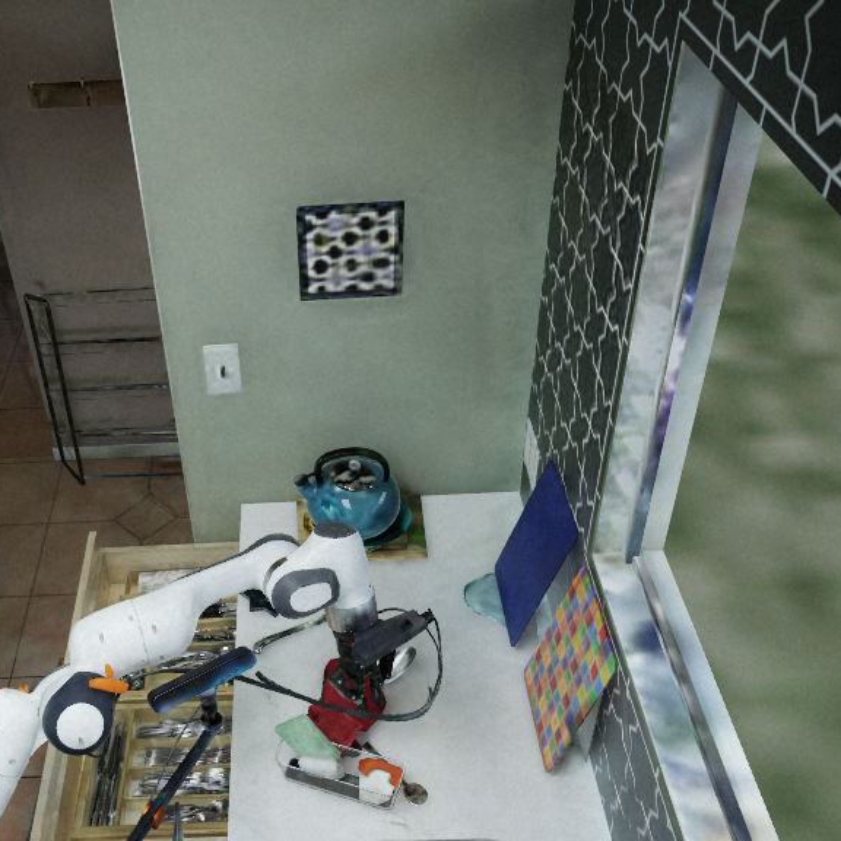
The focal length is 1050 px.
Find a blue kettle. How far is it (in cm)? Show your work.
Pixel: (320, 500)
Edges: (331, 451), (371, 537)
Size in pixels = sqrt((371 - 331)^2 + (537 - 451)^2) = 95 px
Physical size: about 20.8 cm
Depth = focal length * physical size / size in pixels = 1050 * 20.8 / 95 = 229.9 cm
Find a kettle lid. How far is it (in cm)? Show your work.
Pixel: (345, 470)
Edges: (330, 475), (374, 475)
Size in pixels = 374 - 330 = 44 px
Physical size: about 9.7 cm
Depth = focal length * physical size / size in pixels = 1050 * 9.7 / 44 = 231.5 cm
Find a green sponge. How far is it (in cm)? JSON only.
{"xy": [305, 738], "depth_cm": 185.2}
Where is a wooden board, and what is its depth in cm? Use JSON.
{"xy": [418, 546], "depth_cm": 229.9}
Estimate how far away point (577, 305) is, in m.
1.821
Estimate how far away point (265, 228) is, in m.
2.011
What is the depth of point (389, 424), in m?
2.312
